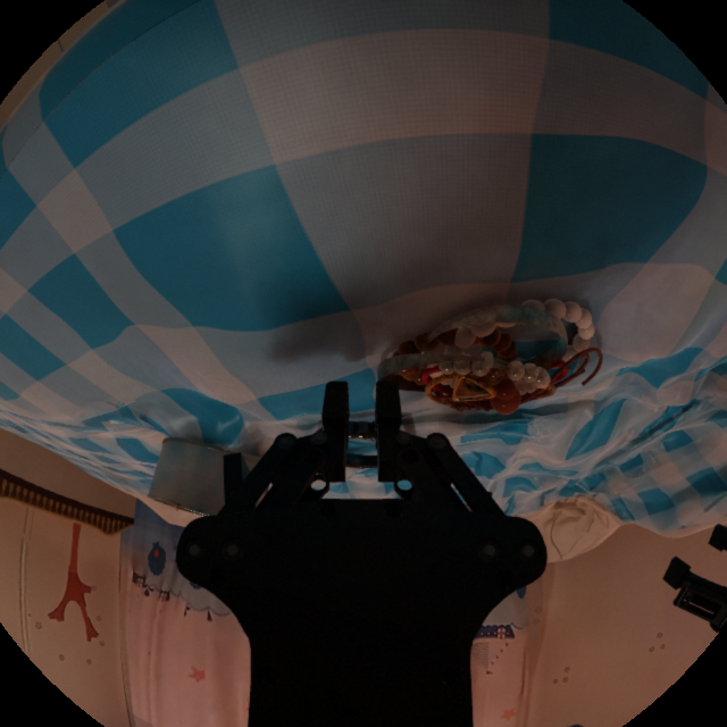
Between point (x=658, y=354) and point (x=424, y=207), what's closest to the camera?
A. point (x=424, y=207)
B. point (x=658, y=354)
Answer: A
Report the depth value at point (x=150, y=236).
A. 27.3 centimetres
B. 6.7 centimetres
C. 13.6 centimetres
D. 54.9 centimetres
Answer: B
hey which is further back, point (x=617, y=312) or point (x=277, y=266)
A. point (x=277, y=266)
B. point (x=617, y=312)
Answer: B
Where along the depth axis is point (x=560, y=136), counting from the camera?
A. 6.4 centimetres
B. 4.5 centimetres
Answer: B
